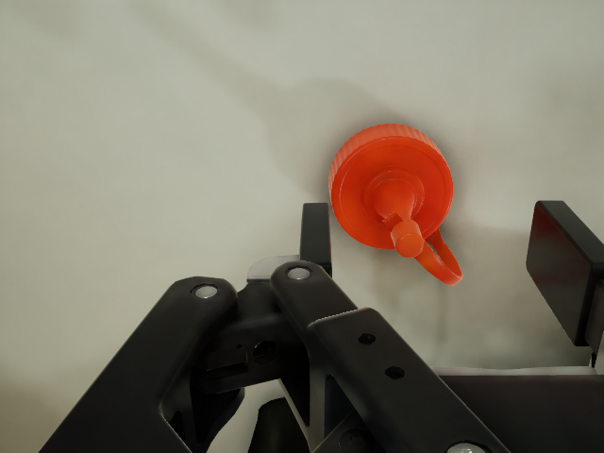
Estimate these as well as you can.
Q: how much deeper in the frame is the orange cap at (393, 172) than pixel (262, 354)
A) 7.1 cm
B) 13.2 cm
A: A) 7.1 cm
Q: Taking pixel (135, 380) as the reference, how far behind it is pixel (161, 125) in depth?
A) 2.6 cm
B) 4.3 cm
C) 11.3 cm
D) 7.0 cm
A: C) 11.3 cm
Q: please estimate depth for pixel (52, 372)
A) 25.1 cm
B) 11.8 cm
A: A) 25.1 cm
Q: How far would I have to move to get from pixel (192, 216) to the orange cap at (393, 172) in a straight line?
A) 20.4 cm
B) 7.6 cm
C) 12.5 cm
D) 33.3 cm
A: B) 7.6 cm
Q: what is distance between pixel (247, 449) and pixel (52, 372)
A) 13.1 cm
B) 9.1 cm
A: B) 9.1 cm
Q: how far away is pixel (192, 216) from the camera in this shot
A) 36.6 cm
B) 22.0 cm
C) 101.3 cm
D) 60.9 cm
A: B) 22.0 cm
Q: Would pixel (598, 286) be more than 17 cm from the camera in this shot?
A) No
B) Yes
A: A) No
